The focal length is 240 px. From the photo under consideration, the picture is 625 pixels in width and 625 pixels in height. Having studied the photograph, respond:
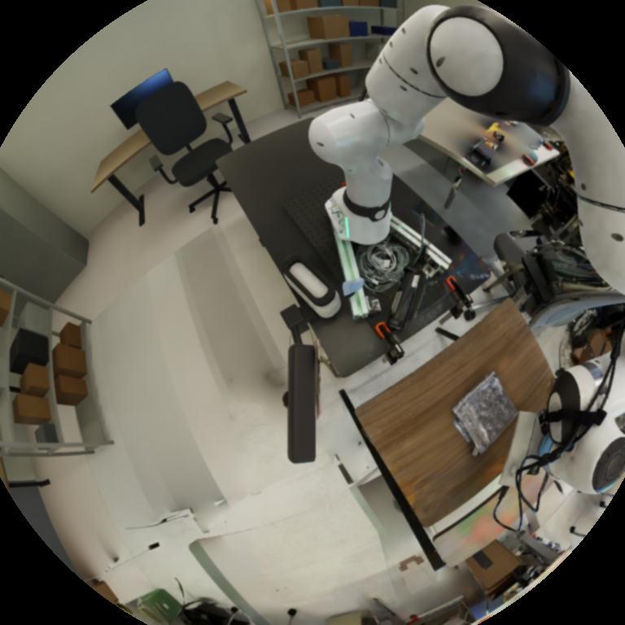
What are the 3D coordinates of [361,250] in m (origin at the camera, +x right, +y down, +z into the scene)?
(0.149, -0.188, 0.709)

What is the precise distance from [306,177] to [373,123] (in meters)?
0.619

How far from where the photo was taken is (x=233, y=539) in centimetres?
103.0

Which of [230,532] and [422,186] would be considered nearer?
[230,532]

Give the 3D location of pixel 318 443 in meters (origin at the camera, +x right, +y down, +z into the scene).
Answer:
(0.033, 0.720, 1.201)

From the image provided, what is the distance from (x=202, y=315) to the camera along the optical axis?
1.544 metres

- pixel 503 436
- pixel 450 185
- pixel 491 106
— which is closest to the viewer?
pixel 491 106

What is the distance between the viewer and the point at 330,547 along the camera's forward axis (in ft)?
3.169

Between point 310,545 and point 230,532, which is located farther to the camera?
point 230,532

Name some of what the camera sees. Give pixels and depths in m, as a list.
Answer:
- grey cloth (487, 401): 0.517 m

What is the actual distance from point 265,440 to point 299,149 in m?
1.531

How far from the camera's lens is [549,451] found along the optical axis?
0.196 m

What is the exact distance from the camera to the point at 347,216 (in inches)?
23.42

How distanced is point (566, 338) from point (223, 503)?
2675 millimetres

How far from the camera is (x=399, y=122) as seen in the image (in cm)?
31.0

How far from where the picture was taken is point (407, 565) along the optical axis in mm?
836

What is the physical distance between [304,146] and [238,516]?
2.099m

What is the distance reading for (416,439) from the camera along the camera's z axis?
1.780 ft
